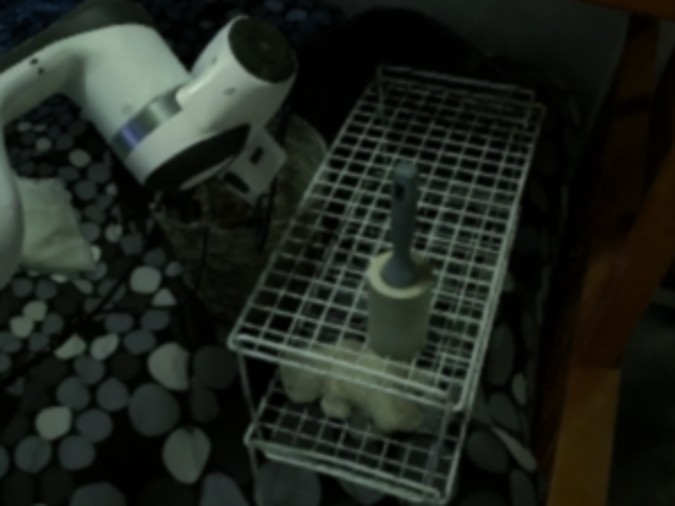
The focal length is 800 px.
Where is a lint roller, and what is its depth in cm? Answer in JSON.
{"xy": [398, 308], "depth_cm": 75.5}
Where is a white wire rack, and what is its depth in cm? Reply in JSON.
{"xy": [285, 450], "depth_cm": 93.3}
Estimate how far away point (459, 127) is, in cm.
157.0
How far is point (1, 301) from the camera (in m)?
1.277
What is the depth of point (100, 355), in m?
1.233
